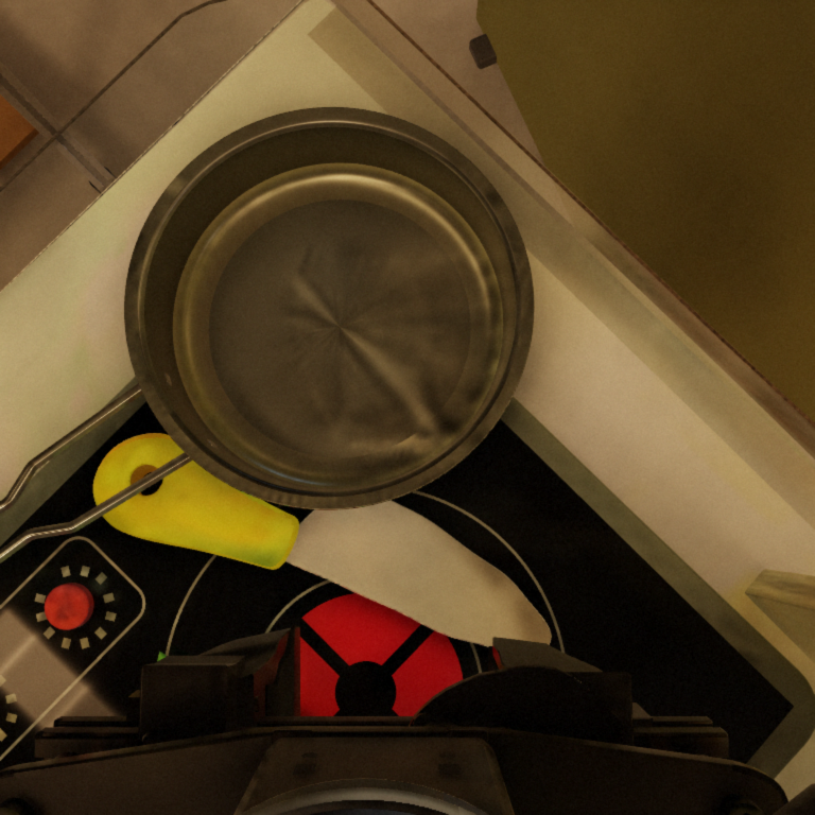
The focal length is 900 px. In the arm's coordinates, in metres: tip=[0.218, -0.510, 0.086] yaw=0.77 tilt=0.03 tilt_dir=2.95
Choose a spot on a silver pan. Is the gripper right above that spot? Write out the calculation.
Silver pan: pixel (306, 329)
Spot straight below the gripper: (398, 643)
Offset right in the picture: about -0.026 m
Offset up in the picture: about 0.084 m
Picture right, in the arm's axes = (cos(yaw), sin(yaw)) = (cos(0.77), sin(0.77)) = (0.718, 0.696)
Picture up, in the arm's axes = (-sin(yaw), cos(yaw)) = (-0.696, 0.718)
Move = offset right * picture right + offset up * picture up = -0.026 * (0.718, 0.696) + 0.084 * (-0.696, 0.718) = (-0.077, 0.042) m
Target = tip + move = (0.218, -0.510) + (-0.077, 0.042) = (0.141, -0.468) m
Distance to move = sqrt((-0.077)^2 + 0.042^2) = 0.088 m
Lined up (within 0.02 m)? 0.088 >= 0.02, so no
